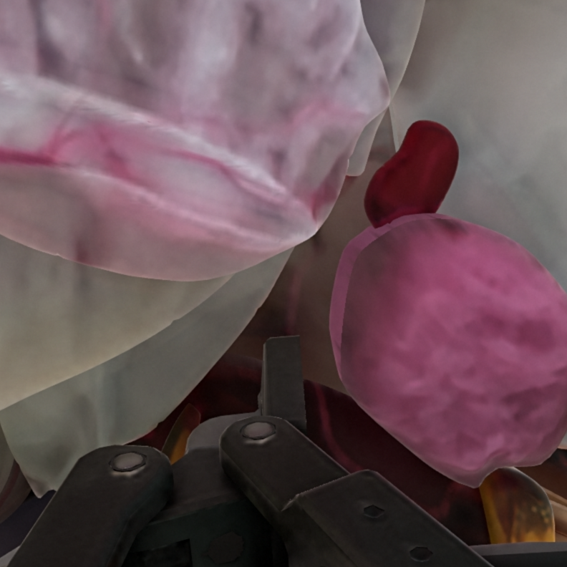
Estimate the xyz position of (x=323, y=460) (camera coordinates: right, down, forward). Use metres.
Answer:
(0.005, 0.024, 0.109)

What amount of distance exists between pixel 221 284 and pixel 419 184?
0.192 feet

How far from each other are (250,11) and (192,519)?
0.08m

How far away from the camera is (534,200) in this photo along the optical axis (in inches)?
7.67

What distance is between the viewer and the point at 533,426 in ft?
0.48

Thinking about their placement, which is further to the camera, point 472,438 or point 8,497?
point 8,497

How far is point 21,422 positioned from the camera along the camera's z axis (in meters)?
0.21

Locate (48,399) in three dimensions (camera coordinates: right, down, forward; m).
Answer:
(-0.057, 0.028, 0.197)

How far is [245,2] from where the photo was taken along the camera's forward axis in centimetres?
12.8

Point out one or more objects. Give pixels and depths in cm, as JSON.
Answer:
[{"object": "pink rounded block", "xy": [446, 379], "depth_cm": 15.3}]

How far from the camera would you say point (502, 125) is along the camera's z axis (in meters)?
0.20

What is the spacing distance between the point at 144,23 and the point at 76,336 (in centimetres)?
5.5

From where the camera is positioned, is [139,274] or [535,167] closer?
[139,274]

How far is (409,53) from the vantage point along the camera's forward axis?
16.0cm

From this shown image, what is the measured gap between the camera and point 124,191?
0.12 m

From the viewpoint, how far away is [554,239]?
0.636ft

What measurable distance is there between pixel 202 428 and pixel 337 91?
0.06 meters

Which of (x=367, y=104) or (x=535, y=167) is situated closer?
(x=367, y=104)
